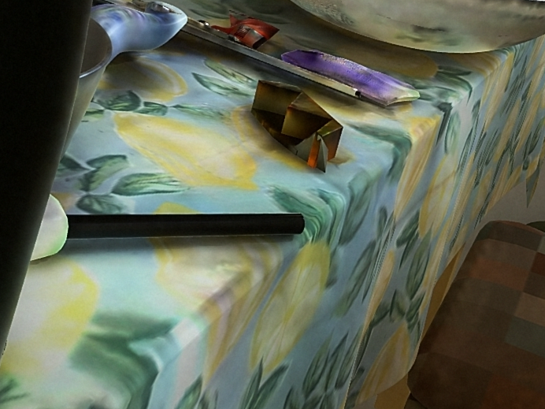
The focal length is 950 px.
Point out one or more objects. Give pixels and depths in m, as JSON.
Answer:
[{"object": "long thin rod", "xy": [194, 223], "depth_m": 0.414}, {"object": "utensil", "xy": [138, 22], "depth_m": 0.575}]

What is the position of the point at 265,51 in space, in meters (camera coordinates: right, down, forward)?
(-0.006, -0.110, 0.681)

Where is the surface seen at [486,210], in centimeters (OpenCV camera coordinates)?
(26.0, 0.7, 114.7)

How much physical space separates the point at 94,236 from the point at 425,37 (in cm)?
40.0

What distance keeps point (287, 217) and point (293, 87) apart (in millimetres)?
147

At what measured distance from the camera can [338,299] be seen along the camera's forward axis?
548mm

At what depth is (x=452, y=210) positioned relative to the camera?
0.812m

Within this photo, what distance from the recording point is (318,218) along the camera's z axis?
0.471 metres

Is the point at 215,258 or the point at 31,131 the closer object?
the point at 31,131

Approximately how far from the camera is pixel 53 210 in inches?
14.93

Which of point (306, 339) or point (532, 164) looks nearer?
point (306, 339)

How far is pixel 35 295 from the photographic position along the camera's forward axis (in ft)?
1.186

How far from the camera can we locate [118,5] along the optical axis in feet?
1.872

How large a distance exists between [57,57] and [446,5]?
48.4 cm

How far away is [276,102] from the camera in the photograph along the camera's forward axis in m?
0.567

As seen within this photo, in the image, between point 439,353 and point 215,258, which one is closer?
point 215,258

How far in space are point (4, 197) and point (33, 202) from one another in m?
0.014

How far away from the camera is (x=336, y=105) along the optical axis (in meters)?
0.617
